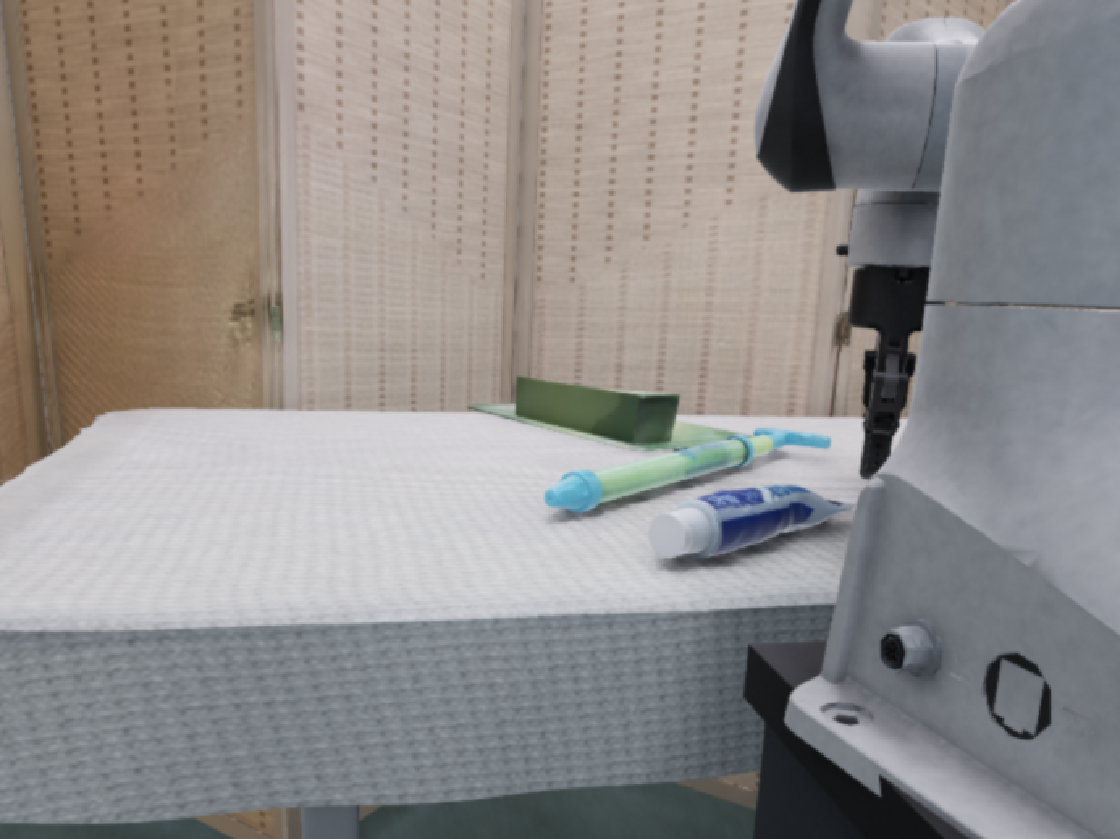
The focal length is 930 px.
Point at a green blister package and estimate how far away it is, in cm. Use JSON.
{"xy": [648, 432], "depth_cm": 97.0}
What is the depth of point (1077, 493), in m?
0.25
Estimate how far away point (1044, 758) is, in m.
0.25
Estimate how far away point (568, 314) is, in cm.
157.6
